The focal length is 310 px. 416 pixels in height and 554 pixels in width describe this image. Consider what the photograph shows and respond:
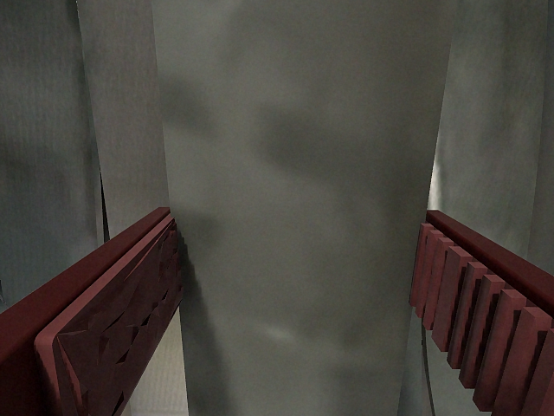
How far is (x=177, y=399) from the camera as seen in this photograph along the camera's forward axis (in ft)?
0.573

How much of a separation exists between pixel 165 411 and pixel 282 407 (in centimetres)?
13.1

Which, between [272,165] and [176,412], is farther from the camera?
[176,412]

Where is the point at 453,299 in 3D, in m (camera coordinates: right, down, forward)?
(0.031, 0.016, 0.054)

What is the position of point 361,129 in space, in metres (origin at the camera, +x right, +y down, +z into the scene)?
(0.017, -0.016, 0.062)

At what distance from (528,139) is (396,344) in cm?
11.6

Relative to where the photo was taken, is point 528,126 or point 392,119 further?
point 528,126

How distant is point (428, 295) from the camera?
6.3cm

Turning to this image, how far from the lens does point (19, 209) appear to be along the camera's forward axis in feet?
0.471

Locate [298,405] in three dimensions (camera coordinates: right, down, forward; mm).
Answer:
(6, 53, 82)

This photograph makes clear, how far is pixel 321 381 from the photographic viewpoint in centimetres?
8.0

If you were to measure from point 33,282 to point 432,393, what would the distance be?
0.224 m

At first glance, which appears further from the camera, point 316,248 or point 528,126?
point 528,126

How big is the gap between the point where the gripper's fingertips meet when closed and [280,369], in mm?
31

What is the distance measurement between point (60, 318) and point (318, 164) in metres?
0.049

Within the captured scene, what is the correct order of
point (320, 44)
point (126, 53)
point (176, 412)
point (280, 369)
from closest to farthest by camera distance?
point (320, 44) → point (280, 369) → point (126, 53) → point (176, 412)

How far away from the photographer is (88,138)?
0.437 feet

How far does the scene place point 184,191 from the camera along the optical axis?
2.61 inches

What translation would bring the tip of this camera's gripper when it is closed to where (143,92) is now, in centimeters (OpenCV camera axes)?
(-5.9, -5.8, 4.9)

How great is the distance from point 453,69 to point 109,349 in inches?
5.75

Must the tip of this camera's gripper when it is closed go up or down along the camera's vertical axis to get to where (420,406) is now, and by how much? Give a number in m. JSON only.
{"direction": "down", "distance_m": 0.103}

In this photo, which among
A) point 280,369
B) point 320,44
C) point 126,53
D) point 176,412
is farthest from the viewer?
point 176,412

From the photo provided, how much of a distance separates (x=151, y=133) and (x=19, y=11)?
0.066m

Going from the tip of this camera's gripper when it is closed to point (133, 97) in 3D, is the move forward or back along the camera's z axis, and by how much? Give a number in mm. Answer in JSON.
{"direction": "forward", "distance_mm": 49}

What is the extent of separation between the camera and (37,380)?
0.107 feet

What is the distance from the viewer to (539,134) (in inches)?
5.17

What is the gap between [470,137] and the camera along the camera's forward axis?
0.433ft
